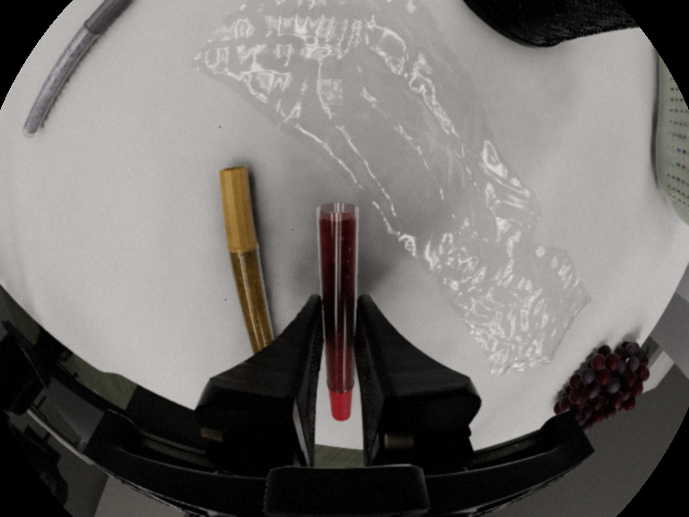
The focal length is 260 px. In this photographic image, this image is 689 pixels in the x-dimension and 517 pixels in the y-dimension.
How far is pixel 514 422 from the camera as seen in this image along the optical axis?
0.241 meters

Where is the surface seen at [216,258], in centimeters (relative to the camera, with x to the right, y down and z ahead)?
(-6.8, 0.0, 12.6)

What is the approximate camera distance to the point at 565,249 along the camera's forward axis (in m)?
0.130

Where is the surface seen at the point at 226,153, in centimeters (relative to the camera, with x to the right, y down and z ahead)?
(-5.4, -4.8, 10.3)

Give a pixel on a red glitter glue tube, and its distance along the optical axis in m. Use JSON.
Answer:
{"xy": [335, 312], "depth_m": 0.101}

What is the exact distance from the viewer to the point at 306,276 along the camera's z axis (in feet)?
0.433

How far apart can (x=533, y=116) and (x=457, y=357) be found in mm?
163

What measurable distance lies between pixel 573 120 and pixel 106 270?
31.6 centimetres

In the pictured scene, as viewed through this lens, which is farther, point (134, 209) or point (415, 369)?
point (134, 209)

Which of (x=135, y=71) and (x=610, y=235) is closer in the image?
(x=135, y=71)

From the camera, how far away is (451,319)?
0.488 ft

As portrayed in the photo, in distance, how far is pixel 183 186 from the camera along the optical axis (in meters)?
0.108

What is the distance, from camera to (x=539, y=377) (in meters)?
0.195

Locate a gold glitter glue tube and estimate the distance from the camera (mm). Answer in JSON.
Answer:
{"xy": [256, 292], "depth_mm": 120}

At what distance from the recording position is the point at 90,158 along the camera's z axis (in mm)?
94

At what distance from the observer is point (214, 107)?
9.3cm

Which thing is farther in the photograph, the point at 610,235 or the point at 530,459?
the point at 610,235

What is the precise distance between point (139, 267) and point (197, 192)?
0.229 feet
